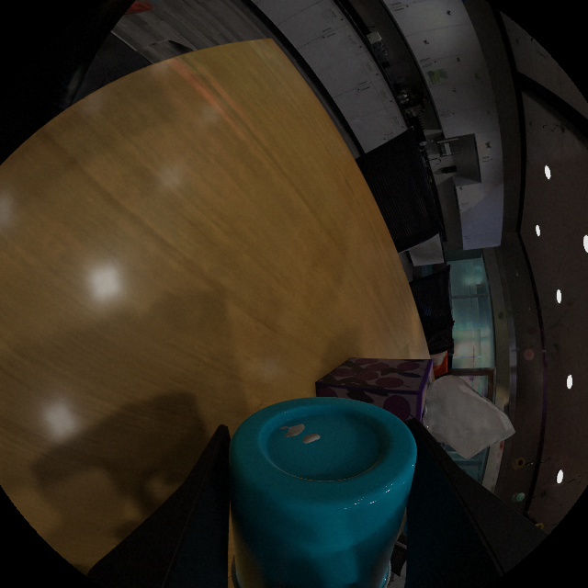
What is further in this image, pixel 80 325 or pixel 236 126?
pixel 236 126

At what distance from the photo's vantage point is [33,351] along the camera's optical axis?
74 mm

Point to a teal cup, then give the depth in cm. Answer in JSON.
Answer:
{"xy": [282, 518], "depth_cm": 4.2}

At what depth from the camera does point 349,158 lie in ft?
1.507

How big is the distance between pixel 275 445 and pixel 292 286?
0.202 m

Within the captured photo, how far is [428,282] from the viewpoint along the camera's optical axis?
1.043 metres

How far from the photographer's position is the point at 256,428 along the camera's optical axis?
0.243 feet

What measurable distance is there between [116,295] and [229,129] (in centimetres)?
19.1

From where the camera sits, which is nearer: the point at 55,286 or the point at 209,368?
the point at 55,286

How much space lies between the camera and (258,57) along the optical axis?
0.787ft

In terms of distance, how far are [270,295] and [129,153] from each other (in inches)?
6.97

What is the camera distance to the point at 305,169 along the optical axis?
1.007 ft

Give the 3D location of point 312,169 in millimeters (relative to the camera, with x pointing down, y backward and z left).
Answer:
(-184, -324, -28)

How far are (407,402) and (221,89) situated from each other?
0.390 m

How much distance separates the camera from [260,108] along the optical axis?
0.784 feet

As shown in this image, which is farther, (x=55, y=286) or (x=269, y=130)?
(x=269, y=130)

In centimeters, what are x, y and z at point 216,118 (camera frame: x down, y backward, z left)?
(-17.3, -18.6, 7.7)

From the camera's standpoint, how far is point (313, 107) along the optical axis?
35.7cm
